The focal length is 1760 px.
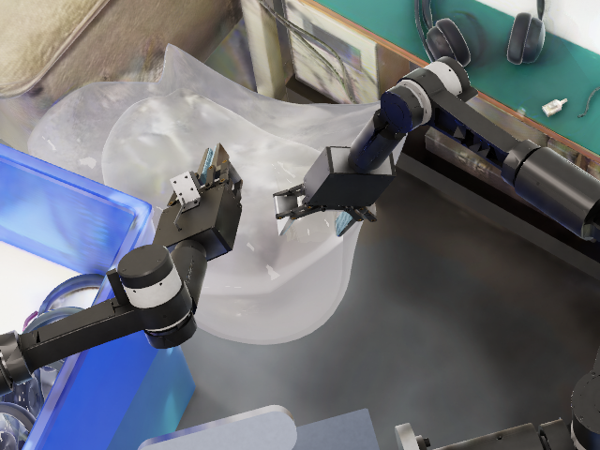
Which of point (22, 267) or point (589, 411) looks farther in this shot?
point (22, 267)

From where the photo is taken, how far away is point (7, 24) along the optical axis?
104.50 inches

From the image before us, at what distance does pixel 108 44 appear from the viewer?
9.330 feet

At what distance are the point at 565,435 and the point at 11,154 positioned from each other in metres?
0.939

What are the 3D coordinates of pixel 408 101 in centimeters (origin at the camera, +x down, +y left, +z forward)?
(-14.9, -13.1, 213.3)

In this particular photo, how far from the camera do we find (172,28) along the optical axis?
3.005 meters

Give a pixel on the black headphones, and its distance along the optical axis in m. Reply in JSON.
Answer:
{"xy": [443, 40], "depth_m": 2.328}

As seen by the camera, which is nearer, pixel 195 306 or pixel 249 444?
pixel 249 444

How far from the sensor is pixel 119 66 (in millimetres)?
2919

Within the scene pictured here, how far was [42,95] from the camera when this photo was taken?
276.8cm

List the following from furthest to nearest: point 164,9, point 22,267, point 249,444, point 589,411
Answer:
1. point 164,9
2. point 22,267
3. point 589,411
4. point 249,444

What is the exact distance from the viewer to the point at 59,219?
2546mm

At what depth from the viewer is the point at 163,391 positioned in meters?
2.834

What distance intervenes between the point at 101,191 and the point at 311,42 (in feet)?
2.094

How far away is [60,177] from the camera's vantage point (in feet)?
7.836

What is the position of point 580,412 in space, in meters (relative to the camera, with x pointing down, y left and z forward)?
(0.190, -0.284, 1.782)

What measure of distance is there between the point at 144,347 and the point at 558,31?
0.753 m

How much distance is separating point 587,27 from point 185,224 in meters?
0.661
